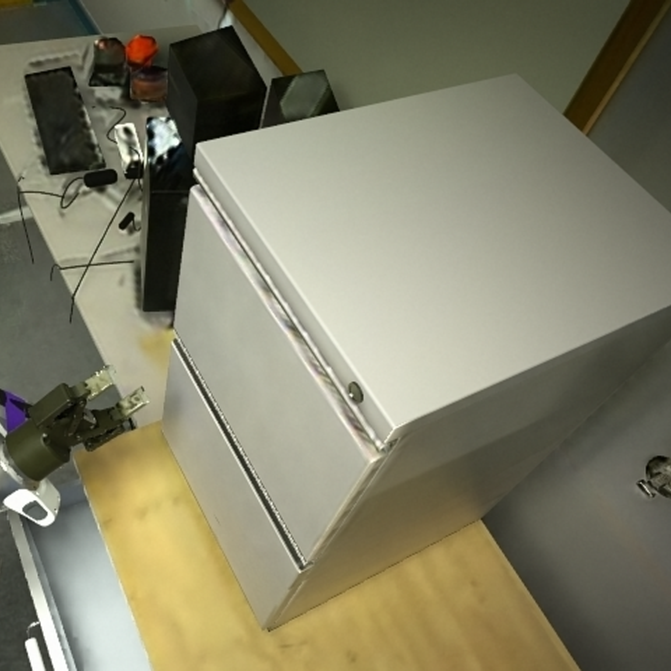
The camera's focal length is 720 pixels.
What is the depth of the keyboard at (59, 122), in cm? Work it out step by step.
Actual size ≈ 14.6 cm
Endpoints: (37, 128), (87, 115)
Size in the image = √((87 - 37)² + (128 - 115)²) = 52 px
Distance = focal length × actual size / size in the image = 720 × 14.6 / 52 = 202.2 cm
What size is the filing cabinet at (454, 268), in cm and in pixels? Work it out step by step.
Actual size ≈ 74.9 cm
Endpoints: (161, 426), (628, 175)
Size in the image = √((628 - 161)² + (426 - 175)²) = 530 px
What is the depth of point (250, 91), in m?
1.37
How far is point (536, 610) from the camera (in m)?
1.24
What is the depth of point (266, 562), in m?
0.99
